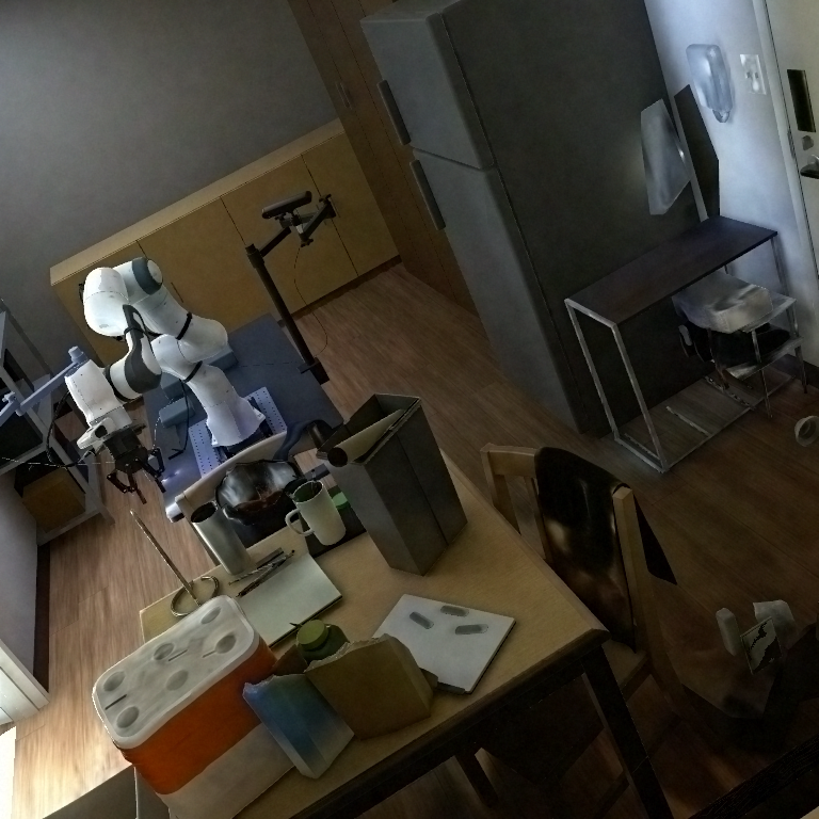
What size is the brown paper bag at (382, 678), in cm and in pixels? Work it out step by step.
Real span ≈ 17.8 cm
Opposite edges: (339, 715), (412, 654)
Apparent span = √((412 - 339)² + (715 - 654)²) = 95 px
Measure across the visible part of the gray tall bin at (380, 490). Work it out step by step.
Real span ≈ 38.0 cm
Opposite edges: (357, 410), (447, 545)
Apparent span = √((447 - 357)² + (545 - 410)²) = 162 px
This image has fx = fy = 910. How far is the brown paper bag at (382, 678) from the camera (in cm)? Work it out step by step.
Depth = focal length × real span / apparent span = 910 × 17.8 / 95 = 170.5 cm
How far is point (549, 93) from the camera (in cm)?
295.6
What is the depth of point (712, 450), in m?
3.236
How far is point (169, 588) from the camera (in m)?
3.886
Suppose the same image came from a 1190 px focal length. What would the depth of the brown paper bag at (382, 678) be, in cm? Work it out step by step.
Depth = focal length × real span / apparent span = 1190 × 17.8 / 95 = 223.0 cm
